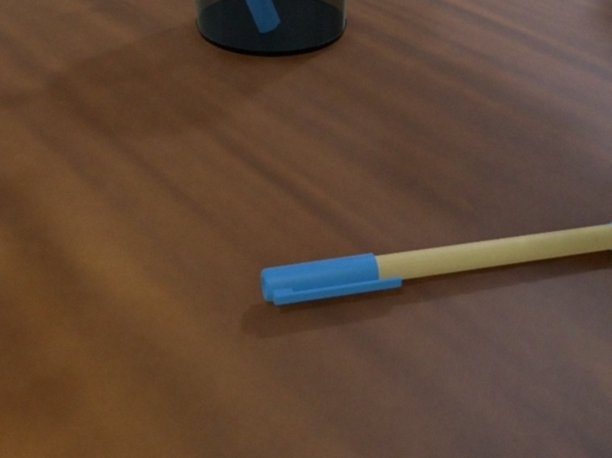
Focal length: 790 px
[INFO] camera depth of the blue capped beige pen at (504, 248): 268 millimeters
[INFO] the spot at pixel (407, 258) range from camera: 262 millimeters
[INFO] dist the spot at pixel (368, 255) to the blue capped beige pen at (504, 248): 48 millimeters
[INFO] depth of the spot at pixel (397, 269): 260 millimeters
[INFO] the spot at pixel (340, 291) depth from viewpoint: 254 millimeters
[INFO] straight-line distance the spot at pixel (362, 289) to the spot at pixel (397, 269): 14 millimeters
